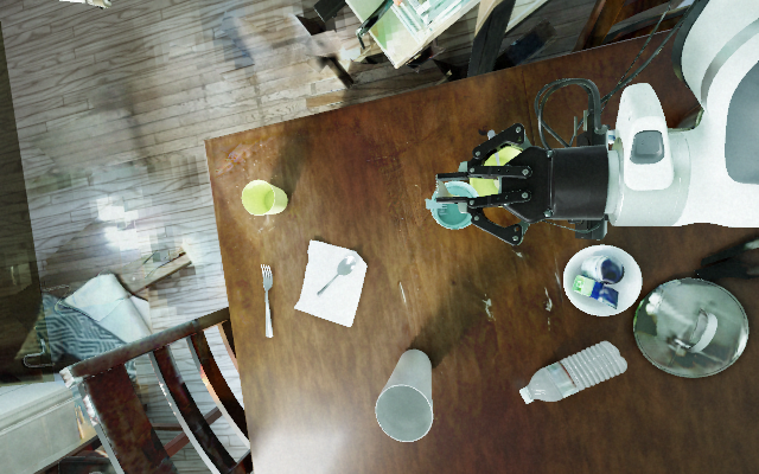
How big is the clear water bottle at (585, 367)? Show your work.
True size ≈ 18.1 cm
Edges: (529, 392), (620, 353)
Apparent size = sqrt((620 - 529)^2 + (392 - 353)^2) = 99 px
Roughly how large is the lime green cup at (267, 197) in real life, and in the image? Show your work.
True size ≈ 9.4 cm
Edges: (241, 197), (286, 197)
Apparent size = 286 - 241 = 45 px
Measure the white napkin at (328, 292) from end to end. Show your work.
True size ≈ 16.8 cm
Edges: (322, 318), (340, 247)
Apparent size = sqrt((340 - 322)^2 + (318 - 247)^2) = 73 px
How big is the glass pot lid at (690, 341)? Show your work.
True size ≈ 19.1 cm
Edges: (690, 278), (690, 378)
Apparent size = 378 - 278 = 100 px
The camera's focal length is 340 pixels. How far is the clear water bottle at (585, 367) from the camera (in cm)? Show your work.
Distance from the camera = focal length * true size / apparent size = 340 * 18.1 / 99 = 62.2 cm
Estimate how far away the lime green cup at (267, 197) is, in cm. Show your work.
Distance from the camera = focal length * true size / apparent size = 340 * 9.4 / 45 = 71.0 cm
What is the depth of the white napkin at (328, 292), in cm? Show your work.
Distance from the camera = focal length * true size / apparent size = 340 * 16.8 / 73 = 78.2 cm
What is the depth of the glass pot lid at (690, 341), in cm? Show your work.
Distance from the camera = focal length * true size / apparent size = 340 * 19.1 / 100 = 64.9 cm
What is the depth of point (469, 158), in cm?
72.9
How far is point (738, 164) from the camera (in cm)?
25.5
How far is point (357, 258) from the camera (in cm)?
77.3
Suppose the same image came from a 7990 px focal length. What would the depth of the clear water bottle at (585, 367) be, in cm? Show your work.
Distance from the camera = focal length * true size / apparent size = 7990 * 18.1 / 99 = 1460.8 cm
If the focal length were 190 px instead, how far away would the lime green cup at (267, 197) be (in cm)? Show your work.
Distance from the camera = focal length * true size / apparent size = 190 * 9.4 / 45 = 39.7 cm
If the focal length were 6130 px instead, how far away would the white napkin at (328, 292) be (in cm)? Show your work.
Distance from the camera = focal length * true size / apparent size = 6130 * 16.8 / 73 = 1410.7 cm
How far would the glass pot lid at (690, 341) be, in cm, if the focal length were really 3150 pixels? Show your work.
Distance from the camera = focal length * true size / apparent size = 3150 * 19.1 / 100 = 601.7 cm
